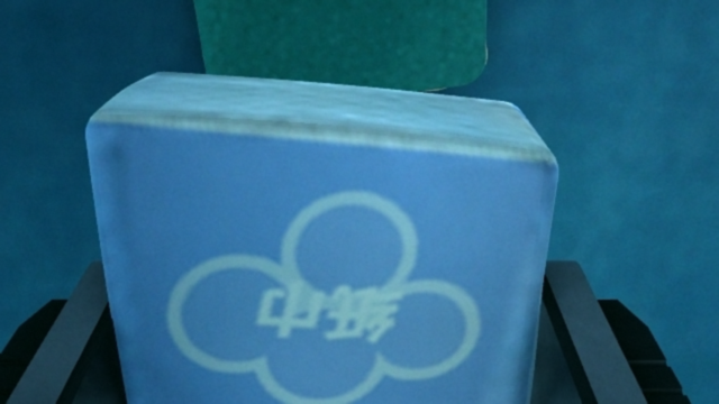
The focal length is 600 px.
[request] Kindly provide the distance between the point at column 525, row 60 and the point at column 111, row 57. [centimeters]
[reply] Around 11.7 cm
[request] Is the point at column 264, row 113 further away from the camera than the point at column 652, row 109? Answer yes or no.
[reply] No
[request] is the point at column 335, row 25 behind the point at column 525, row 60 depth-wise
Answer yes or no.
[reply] No
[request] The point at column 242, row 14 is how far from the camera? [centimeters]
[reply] Around 13.4 cm
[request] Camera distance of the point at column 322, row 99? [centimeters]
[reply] Around 7.1 cm
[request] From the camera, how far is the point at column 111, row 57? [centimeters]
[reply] Around 16.9 cm
